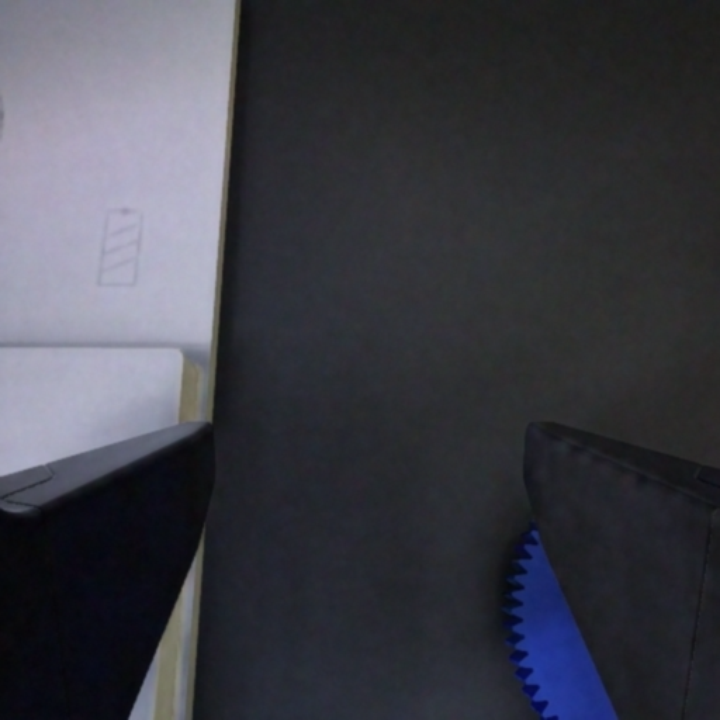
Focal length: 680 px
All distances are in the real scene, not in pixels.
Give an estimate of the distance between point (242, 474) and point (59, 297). 2.3 in
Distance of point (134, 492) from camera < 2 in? no
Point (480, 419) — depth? 6.1 in
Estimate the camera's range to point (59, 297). 6.2 in
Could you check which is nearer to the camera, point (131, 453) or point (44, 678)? point (44, 678)
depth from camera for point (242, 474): 6.0 in
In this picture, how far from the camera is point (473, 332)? 6.3 in
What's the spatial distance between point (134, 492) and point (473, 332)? 3.9 in
